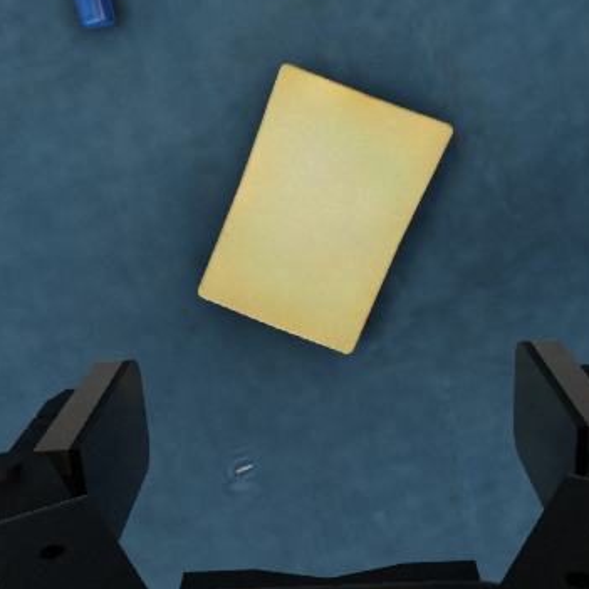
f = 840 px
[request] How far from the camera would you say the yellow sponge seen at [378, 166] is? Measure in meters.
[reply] 0.330 m
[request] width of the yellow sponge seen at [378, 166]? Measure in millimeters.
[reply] 67 mm
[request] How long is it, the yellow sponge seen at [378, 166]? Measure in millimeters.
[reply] 97 mm
